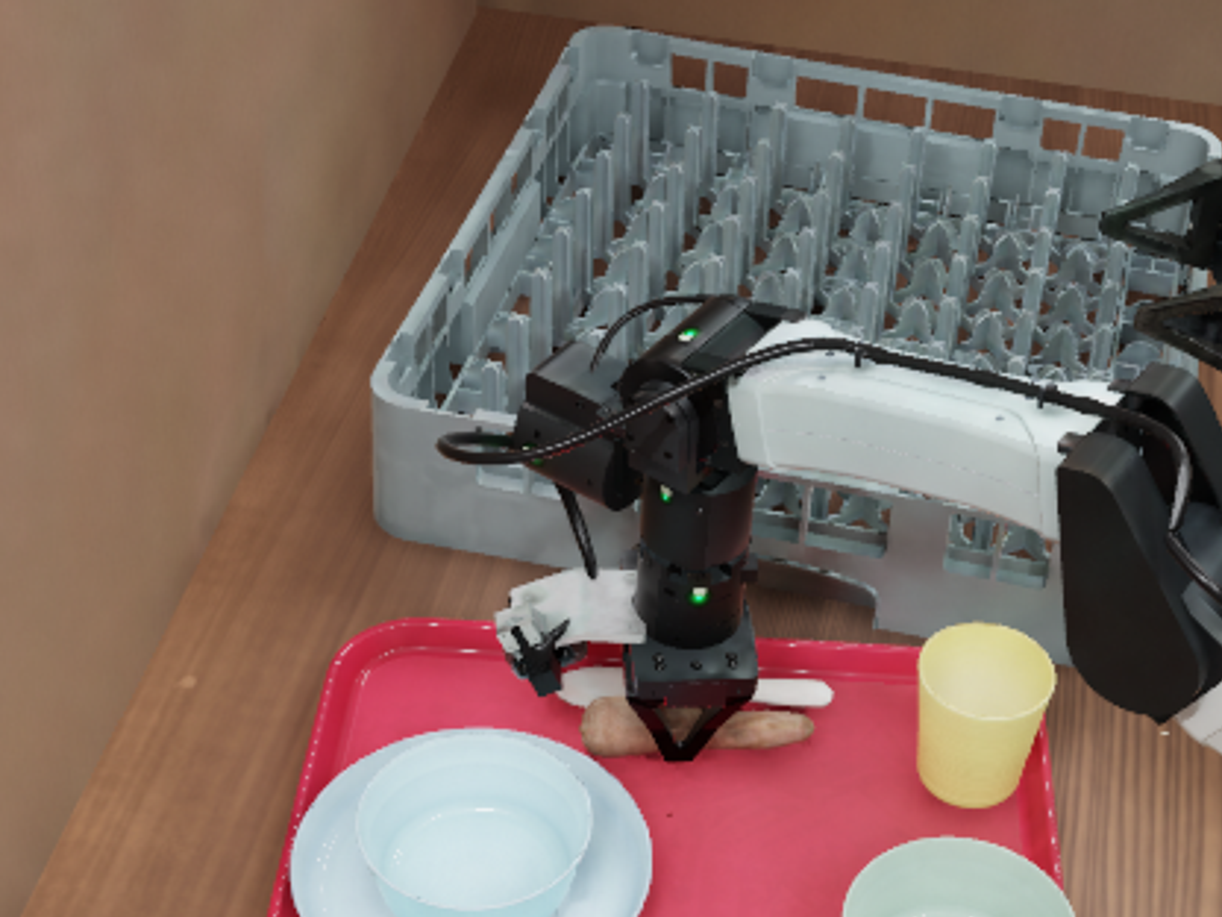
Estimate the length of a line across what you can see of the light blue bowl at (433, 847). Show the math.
True size ~ 12.1 cm
Edge pixels: (379, 885), (581, 784)
Size in pixels = sqrt((581 - 379)**2 + (885 - 784)**2) = 226 px
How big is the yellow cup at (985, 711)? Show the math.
True size ~ 10.2 cm
Edge pixels: (982, 807), (988, 623)
Size in pixels = sqrt((988 - 982)**2 + (807 - 623)**2) = 184 px
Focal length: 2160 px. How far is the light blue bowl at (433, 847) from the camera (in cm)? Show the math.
Depth = focal length * true size / size in pixels = 2160 * 12.1 / 226 = 115.6 cm
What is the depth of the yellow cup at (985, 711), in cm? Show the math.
Depth = focal length * true size / size in pixels = 2160 * 10.2 / 184 = 119.7 cm
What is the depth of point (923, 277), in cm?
156.5
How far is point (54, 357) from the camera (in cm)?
104.8
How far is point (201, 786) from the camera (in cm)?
118.0
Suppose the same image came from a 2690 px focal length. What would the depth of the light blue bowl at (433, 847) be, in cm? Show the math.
Depth = focal length * true size / size in pixels = 2690 * 12.1 / 226 = 144.0 cm
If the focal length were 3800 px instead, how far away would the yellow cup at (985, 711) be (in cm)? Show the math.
Depth = focal length * true size / size in pixels = 3800 * 10.2 / 184 = 210.7 cm
